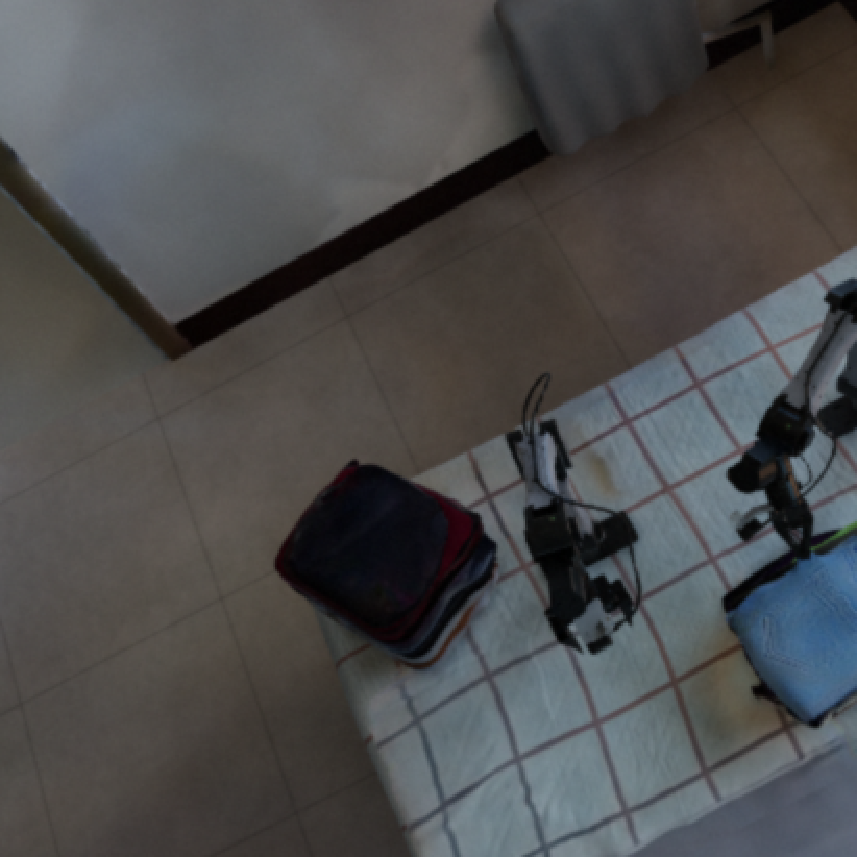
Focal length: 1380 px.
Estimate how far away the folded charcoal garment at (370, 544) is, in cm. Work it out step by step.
Real size ≈ 26.4 cm
Edges: (334, 604), (409, 482)
Size in pixels = √((409 - 334)² + (604 - 482)²) = 143 px
Depth = focal length × real size / size in pixels = 1380 × 26.4 / 143 = 254.8 cm
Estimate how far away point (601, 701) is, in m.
2.62
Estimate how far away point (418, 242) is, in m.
3.83
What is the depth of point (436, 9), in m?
3.26
